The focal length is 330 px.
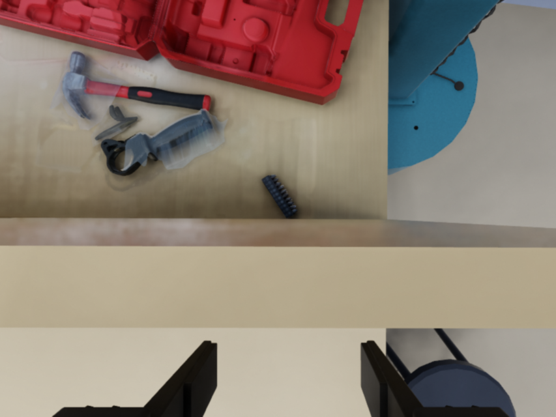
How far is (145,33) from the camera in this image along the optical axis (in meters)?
0.54

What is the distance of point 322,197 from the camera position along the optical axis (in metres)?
0.52

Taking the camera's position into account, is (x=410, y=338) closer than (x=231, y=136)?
No

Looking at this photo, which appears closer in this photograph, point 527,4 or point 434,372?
point 434,372

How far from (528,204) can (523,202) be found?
22mm

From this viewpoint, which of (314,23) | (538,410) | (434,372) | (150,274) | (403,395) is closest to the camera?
(150,274)

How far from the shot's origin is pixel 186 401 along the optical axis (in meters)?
0.13

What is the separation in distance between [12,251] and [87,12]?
1.947 ft

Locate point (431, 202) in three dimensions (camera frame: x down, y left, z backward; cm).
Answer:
(-2.4, -59.3, -124.4)

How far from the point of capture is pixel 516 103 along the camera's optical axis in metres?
1.23

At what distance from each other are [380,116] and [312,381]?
17.07 inches

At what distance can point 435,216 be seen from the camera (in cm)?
124.2

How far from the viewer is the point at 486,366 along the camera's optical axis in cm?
122.1

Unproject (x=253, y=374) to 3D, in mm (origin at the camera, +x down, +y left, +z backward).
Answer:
(261, 36, -526)

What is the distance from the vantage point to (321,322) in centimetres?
7.1

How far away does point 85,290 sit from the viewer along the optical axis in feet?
0.24

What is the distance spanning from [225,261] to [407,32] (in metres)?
0.69
